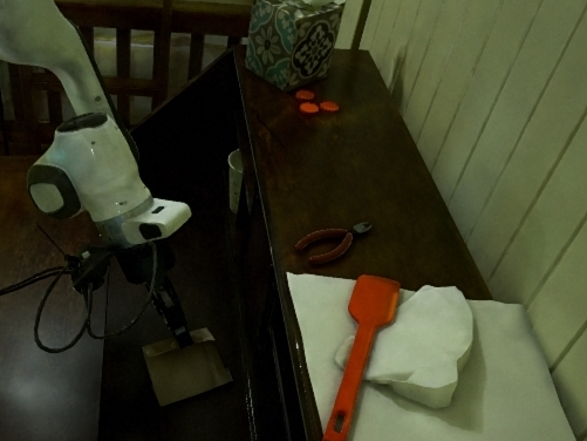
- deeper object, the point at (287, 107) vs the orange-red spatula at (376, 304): the point at (287, 107)
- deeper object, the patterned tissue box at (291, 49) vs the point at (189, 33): the point at (189, 33)
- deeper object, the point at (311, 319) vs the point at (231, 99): the point at (231, 99)
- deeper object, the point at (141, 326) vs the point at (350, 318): the point at (141, 326)
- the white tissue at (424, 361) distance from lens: 73.4 centimeters
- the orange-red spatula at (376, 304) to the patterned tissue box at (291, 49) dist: 52.3 centimeters
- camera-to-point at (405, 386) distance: 72.0 centimeters
